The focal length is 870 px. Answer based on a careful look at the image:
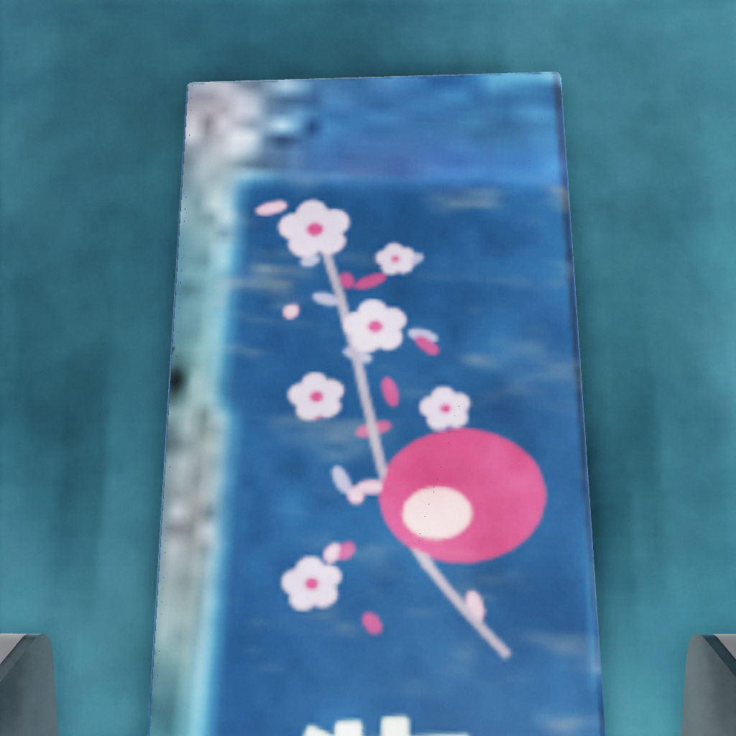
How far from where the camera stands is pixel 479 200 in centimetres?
12.5

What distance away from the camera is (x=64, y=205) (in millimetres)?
156

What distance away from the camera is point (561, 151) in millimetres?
127

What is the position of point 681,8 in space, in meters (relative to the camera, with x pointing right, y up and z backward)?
(0.060, 0.069, -0.167)

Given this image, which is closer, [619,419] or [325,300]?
[325,300]

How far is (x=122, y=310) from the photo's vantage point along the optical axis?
0.151 meters

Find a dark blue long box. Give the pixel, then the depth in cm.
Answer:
(409,481), 11.4 cm

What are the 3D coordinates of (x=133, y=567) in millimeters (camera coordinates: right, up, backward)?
(-38, -32, -139)

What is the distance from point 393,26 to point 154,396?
8.3 cm

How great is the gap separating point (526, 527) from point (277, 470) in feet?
0.109

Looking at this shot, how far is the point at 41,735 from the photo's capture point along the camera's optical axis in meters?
0.103

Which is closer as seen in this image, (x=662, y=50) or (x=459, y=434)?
(x=459, y=434)

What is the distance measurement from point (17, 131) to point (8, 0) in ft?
0.095

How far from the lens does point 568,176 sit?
15.8 centimetres

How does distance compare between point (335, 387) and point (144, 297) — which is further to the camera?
point (144, 297)

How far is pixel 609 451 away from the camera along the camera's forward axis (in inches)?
5.66

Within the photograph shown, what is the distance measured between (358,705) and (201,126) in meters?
0.084

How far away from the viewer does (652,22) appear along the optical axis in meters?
0.166
